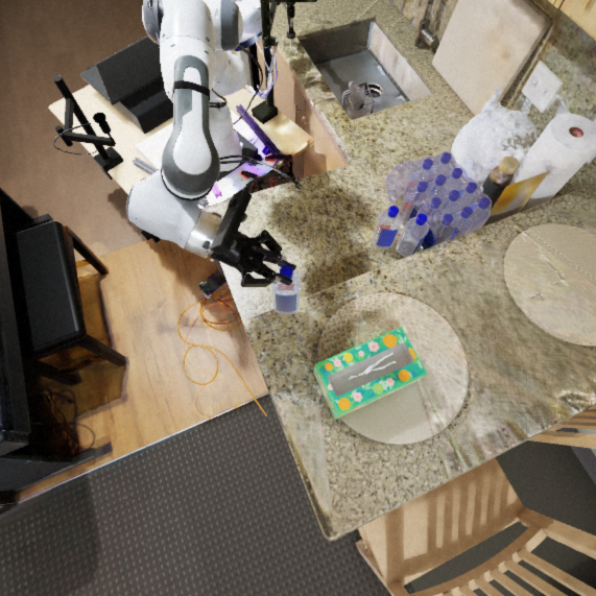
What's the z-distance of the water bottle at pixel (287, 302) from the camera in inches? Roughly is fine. 36 in
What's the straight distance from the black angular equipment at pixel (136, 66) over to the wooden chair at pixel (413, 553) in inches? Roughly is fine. 74 in
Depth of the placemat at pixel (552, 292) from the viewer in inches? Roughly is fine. 42 in
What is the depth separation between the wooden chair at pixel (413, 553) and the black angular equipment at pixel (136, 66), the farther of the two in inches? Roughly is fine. 12 in
